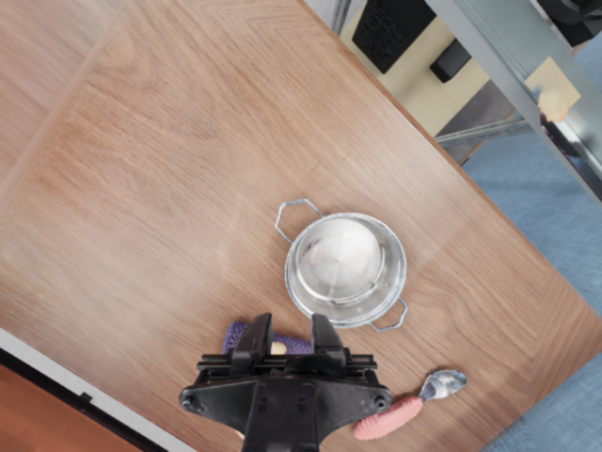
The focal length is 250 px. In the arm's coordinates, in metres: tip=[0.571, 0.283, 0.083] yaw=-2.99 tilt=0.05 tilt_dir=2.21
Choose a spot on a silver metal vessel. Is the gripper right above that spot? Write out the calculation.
Silver metal vessel: pixel (354, 287)
Where the gripper would land: (291, 291)
Error right in the picture ≈ 0.059 m
Error up in the picture ≈ 0.004 m
Picture right, in the arm's axes = (cos(yaw), sin(yaw)) = (cos(-2.99), sin(-2.99)) = (-0.989, -0.151)
Picture up, in the arm's axes = (-sin(yaw), cos(yaw)) = (0.151, -0.989)
Move = error right * picture right + error up * picture up = 0.059 * (-0.989, -0.151) + 0.004 * (0.151, -0.989) = (-0.058, -0.013) m
Target = tip + move = (0.571, 0.283) + (-0.058, -0.013) = (0.513, 0.270) m
Length of the move = sqrt((-0.058)^2 + (-0.013)^2) = 0.059 m
Lined up (within 0.02 m)? 0.059 >= 0.02, so no
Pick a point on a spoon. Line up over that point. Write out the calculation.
Spoon: pixel (435, 388)
Where the gripper would land: (291, 291)
Error right in the picture ≈ 0.148 m
Error up in the picture ≈ -0.110 m
Picture right, in the arm's axes = (cos(yaw), sin(yaw)) = (cos(-2.99), sin(-2.99)) = (-0.989, -0.151)
Picture up, in the arm's axes = (-sin(yaw), cos(yaw)) = (0.151, -0.989)
Move = error right * picture right + error up * picture up = 0.148 * (-0.989, -0.151) + (-0.110) * (0.151, -0.989) = (-0.163, 0.086) m
Target = tip + move = (0.571, 0.283) + (-0.163, 0.086) = (0.408, 0.369) m
Length of the move = sqrt((-0.163)^2 + 0.086^2) = 0.184 m
Lined up already (within 0.02 m)? 0.184 >= 0.02, so no
